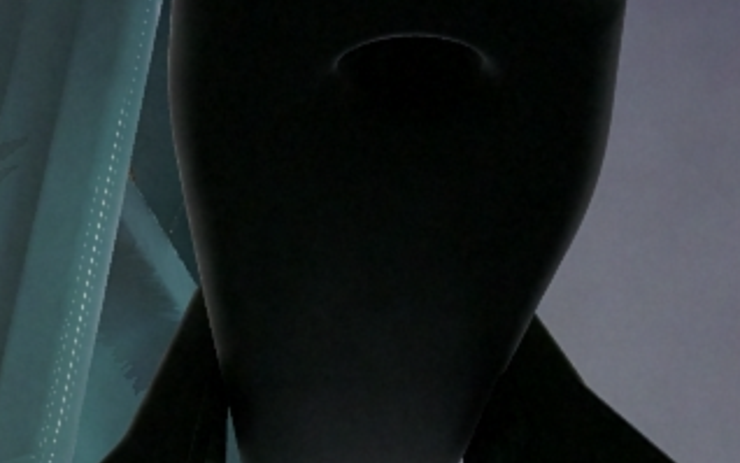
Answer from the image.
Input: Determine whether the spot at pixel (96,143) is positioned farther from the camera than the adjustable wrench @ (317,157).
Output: Yep
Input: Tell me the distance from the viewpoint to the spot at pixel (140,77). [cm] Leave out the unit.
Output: 23.8
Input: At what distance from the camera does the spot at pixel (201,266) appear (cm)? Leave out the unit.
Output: 8.5
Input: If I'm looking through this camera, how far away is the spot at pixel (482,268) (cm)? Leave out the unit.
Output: 8.3
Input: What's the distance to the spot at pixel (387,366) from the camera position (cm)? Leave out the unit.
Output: 9.8
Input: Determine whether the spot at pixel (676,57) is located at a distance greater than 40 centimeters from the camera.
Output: Yep
